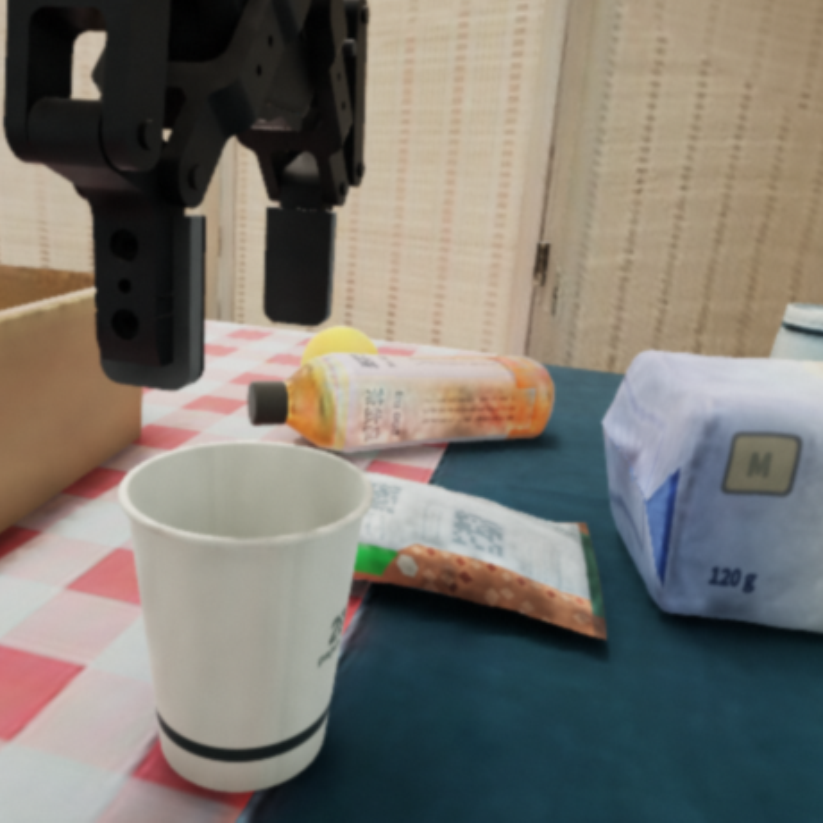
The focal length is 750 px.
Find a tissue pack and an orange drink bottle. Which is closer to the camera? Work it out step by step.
Tissue pack: pixel (755, 439), depth ≈ 29.1 cm
Orange drink bottle: pixel (512, 407), depth ≈ 51.4 cm
Depths: 29.1 < 51.4
Answer: tissue pack
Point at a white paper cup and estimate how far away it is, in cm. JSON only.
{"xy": [253, 516], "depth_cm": 25.7}
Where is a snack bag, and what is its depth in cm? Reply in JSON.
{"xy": [449, 528], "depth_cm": 32.5}
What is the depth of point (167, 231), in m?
0.152
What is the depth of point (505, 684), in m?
0.275
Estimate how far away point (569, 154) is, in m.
0.775
